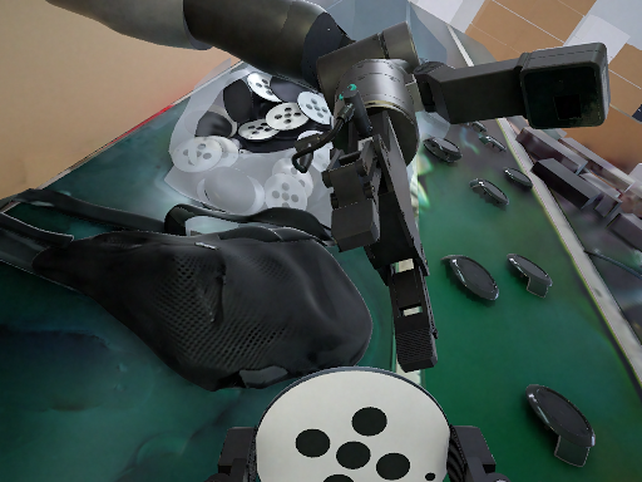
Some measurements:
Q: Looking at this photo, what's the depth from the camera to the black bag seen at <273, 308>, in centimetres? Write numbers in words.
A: forty-five centimetres
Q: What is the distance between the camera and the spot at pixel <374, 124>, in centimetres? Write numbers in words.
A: thirty-two centimetres
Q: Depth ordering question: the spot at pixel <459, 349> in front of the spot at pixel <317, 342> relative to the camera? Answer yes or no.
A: no
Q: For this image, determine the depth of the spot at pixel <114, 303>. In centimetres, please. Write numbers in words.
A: forty-three centimetres
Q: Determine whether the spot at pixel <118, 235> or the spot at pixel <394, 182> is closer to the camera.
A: the spot at pixel <394, 182>
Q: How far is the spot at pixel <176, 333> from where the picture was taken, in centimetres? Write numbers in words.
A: forty-one centimetres
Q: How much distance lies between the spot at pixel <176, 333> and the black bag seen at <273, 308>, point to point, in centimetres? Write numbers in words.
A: eight centimetres
